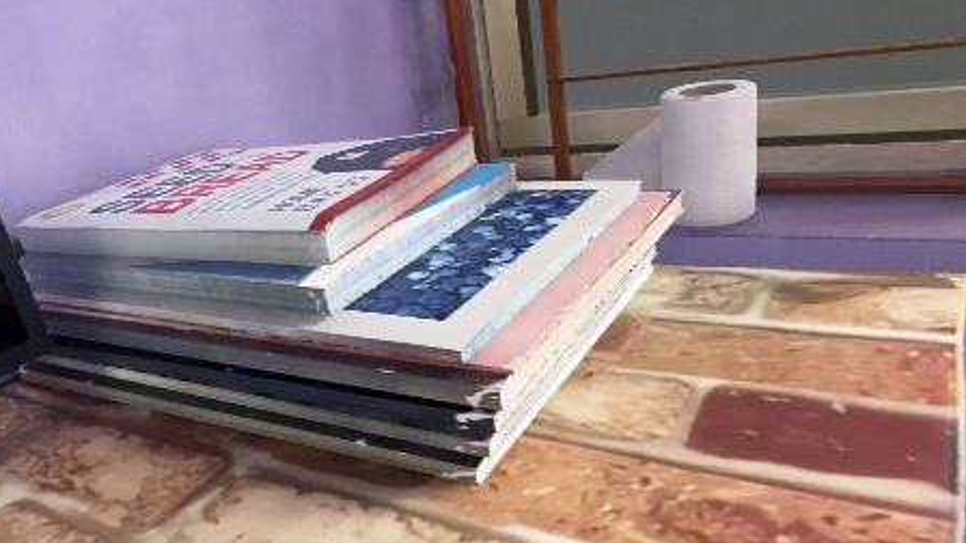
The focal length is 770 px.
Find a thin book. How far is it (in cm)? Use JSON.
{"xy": [453, 440], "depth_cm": 28.3}
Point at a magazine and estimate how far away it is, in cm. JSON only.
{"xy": [492, 276], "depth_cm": 32.2}
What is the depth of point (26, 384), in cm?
44.0
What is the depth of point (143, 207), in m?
0.40
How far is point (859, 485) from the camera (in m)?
0.25
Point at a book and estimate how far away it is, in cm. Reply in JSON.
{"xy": [440, 382], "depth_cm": 27.8}
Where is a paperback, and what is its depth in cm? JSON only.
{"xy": [343, 190], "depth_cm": 35.7}
